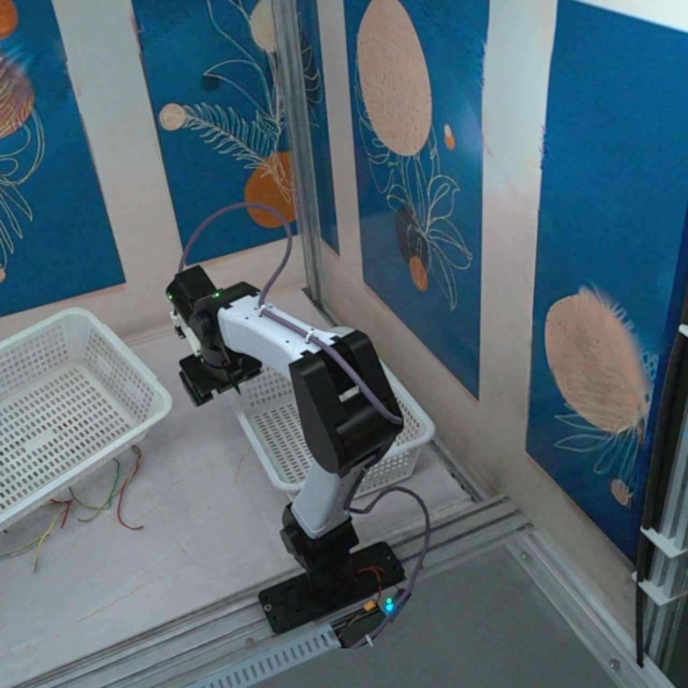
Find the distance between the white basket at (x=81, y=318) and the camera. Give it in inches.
About 53 inches
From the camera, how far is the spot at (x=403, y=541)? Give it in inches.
About 48 inches
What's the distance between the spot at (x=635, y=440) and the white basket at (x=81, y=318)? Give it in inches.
About 35 inches
